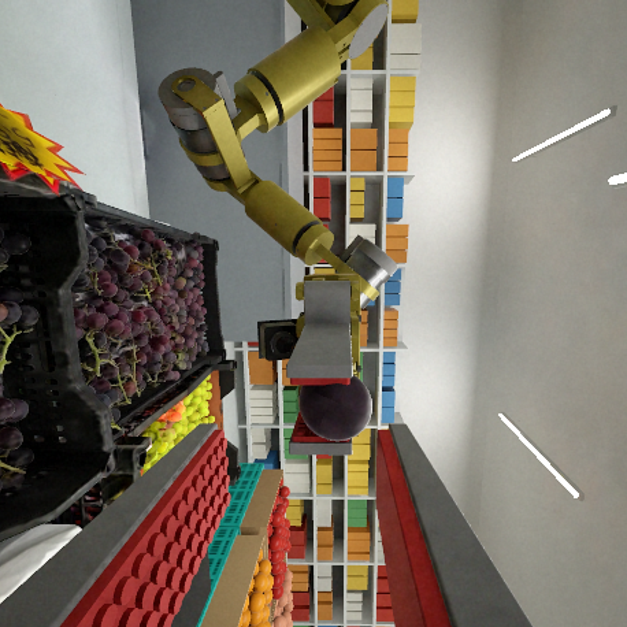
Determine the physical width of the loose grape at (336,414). roughly 2.5 centimeters
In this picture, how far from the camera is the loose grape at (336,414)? roughly 11.5 centimeters
